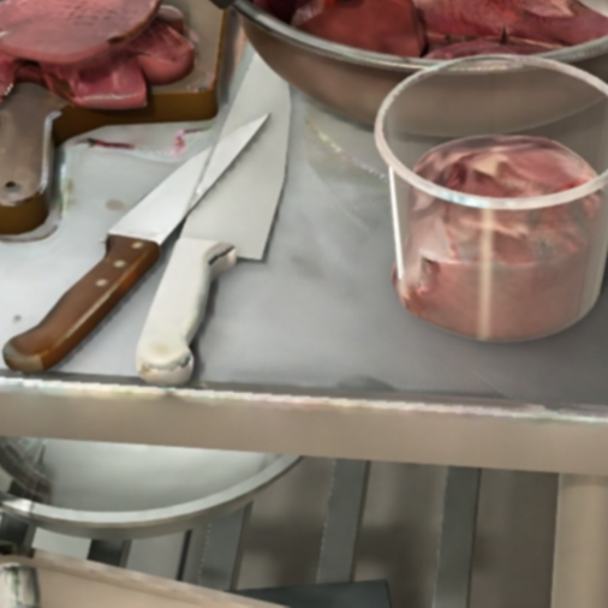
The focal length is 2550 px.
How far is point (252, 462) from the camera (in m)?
2.289
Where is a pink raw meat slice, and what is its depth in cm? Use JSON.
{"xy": [96, 11], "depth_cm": 162.9}
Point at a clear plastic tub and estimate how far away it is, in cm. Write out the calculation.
Pixel: (478, 230)
Opposite edges: (456, 335), (524, 55)
Span in the image = sqrt((524 - 456)^2 + (335 - 55)^2) = 288 px
True span: about 17.1 cm
Depth = focal length * true span / span in the image = 2550 * 17.1 / 288 = 151.4 cm
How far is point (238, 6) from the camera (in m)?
1.565
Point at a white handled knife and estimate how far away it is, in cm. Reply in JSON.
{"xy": [257, 184], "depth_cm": 158.0}
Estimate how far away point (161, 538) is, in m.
2.593
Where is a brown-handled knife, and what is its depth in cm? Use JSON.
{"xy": [132, 262], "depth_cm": 150.2}
